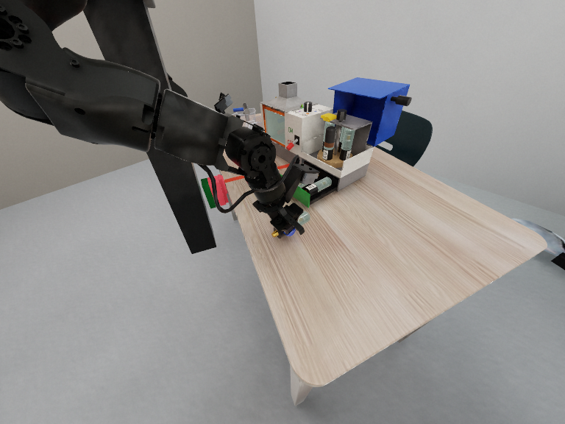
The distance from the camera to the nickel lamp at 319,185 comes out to 21.2 in.
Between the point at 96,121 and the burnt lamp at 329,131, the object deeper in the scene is the burnt lamp at 329,131.
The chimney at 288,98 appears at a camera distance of 24.9 in.
